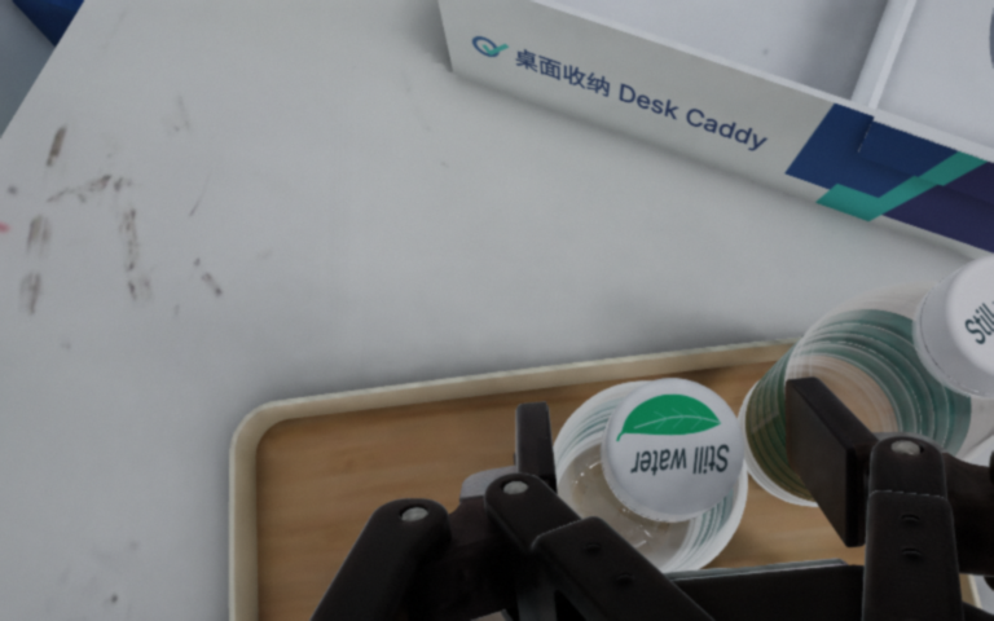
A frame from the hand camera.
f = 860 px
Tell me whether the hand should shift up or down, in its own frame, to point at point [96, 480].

down

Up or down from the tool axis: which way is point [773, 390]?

down

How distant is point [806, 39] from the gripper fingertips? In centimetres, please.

30.8cm

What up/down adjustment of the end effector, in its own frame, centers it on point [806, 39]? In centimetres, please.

up by 8.8cm

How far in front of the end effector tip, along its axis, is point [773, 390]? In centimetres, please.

9.3cm

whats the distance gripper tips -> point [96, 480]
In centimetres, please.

30.2cm

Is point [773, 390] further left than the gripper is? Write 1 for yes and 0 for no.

0

